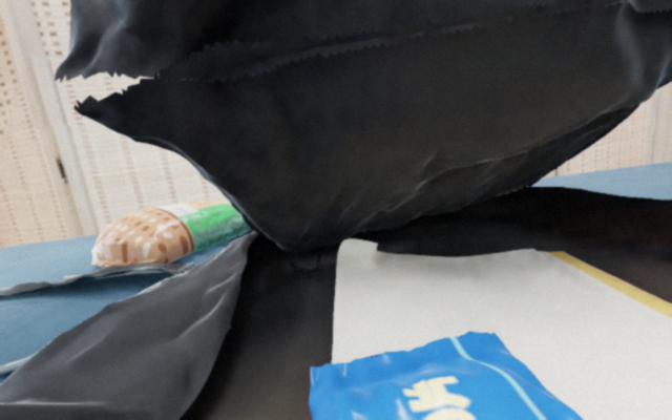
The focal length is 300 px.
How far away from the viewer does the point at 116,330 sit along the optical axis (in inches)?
5.17

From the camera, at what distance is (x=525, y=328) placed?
0.121m

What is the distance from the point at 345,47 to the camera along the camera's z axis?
0.098 meters

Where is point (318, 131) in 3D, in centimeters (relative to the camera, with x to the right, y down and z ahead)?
(-0.8, -3.4, 13.0)

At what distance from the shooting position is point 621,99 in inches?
5.40

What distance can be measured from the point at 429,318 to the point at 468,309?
2.1 cm

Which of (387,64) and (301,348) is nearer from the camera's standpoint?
(387,64)

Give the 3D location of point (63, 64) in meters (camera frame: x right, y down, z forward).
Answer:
(-0.079, -0.042, 0.086)

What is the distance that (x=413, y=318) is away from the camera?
13.1cm

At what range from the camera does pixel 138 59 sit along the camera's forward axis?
91mm

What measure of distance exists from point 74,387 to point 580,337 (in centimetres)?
18.4

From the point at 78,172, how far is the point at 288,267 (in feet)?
1.964

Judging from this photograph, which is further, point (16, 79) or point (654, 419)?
point (16, 79)

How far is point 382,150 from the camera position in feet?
0.473

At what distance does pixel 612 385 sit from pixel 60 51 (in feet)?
2.759

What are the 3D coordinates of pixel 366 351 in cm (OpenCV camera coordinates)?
(1.2, 5.4, 11.2)

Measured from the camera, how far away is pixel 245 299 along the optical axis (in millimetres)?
201

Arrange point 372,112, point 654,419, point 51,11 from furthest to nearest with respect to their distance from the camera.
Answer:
point 51,11, point 372,112, point 654,419

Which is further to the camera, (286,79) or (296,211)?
(296,211)

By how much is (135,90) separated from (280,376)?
0.121 m

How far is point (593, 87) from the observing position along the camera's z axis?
0.123 meters

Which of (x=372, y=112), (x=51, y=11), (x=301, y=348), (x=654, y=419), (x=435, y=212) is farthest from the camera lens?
(x=51, y=11)

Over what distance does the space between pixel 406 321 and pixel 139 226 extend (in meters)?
0.290
